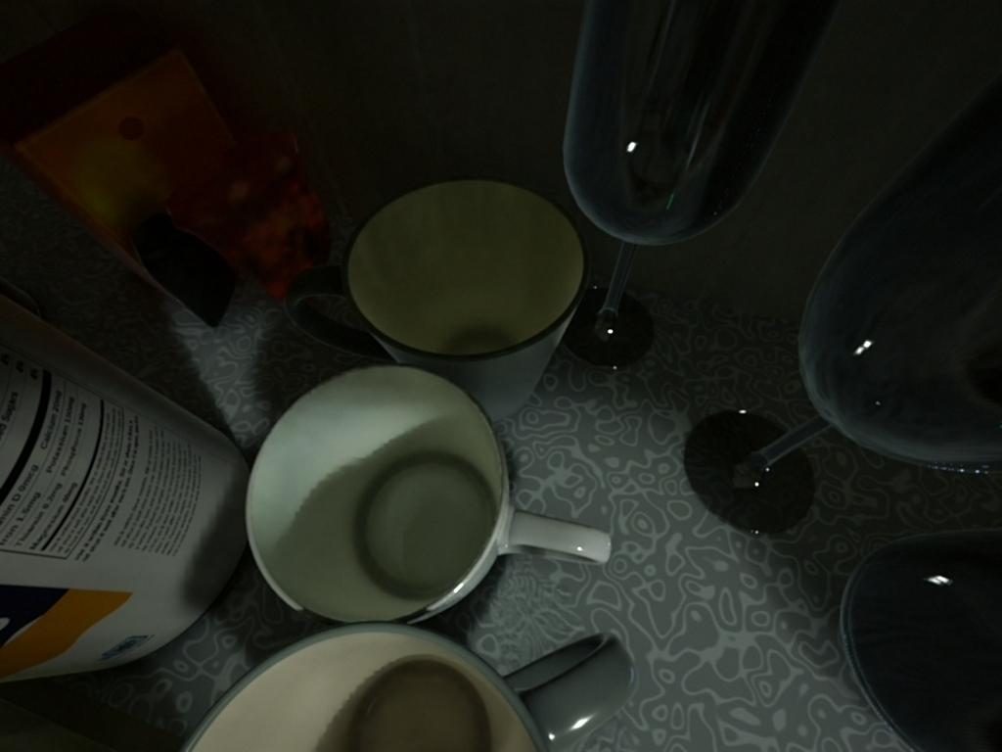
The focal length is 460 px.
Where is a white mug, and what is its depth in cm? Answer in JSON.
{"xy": [341, 471], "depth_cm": 20.7}
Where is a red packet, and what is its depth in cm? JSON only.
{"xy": [231, 202], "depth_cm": 21.3}
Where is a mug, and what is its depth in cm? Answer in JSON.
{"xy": [482, 274], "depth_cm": 24.8}
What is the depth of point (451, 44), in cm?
20.5
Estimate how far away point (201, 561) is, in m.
0.20
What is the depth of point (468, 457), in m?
0.23
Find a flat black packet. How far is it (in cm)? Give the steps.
Location: (182, 274)
Edges: (138, 226), (229, 303)
Apparent size = √((229 - 138)² + (303 - 226)²) = 119 px
Actual size ≈ 6.8 cm
Distance = focal length · actual size / apparent size = 460 · 6.8 / 119 = 26.3 cm
